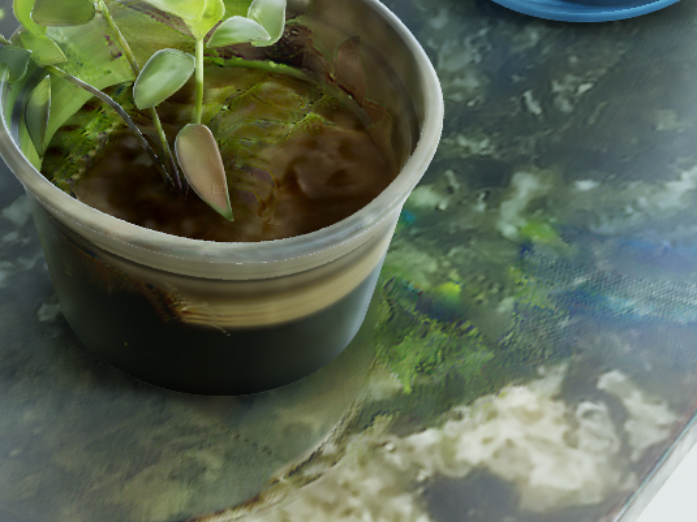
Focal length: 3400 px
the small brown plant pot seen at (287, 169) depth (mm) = 906
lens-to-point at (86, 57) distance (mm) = 912
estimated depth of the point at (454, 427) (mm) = 895
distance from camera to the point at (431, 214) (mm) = 949
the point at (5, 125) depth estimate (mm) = 864
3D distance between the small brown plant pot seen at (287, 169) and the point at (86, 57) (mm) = 62
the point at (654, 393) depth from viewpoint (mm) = 907
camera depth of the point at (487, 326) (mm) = 921
